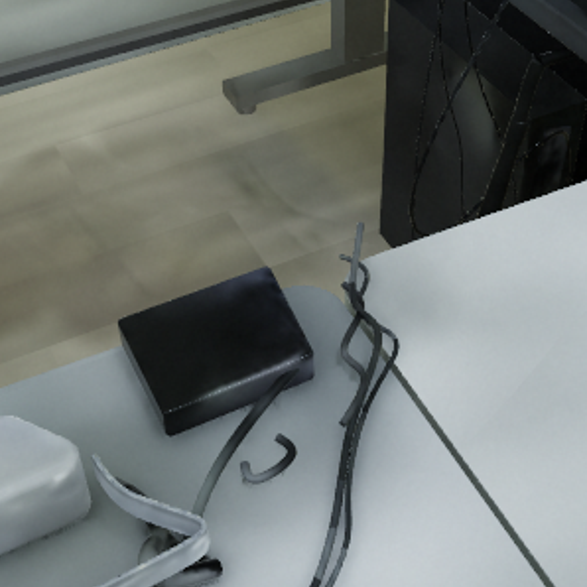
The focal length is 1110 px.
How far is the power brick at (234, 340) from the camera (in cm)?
78.2
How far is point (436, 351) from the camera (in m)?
0.80
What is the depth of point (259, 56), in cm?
234.9
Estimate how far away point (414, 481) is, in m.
0.72
